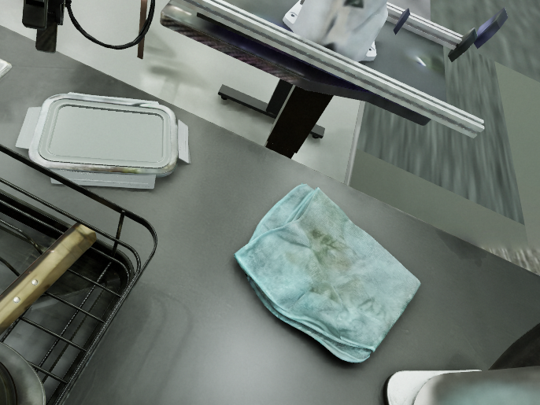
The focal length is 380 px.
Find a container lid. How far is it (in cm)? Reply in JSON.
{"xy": [57, 124], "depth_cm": 50.1}
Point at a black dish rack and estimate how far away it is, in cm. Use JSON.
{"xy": [109, 280], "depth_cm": 39.2}
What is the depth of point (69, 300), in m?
0.377
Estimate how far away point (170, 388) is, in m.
0.374
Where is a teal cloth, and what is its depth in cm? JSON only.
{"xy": [304, 237], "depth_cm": 49.2}
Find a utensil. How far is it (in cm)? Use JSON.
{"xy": [62, 247], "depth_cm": 34.7}
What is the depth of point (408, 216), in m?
0.590
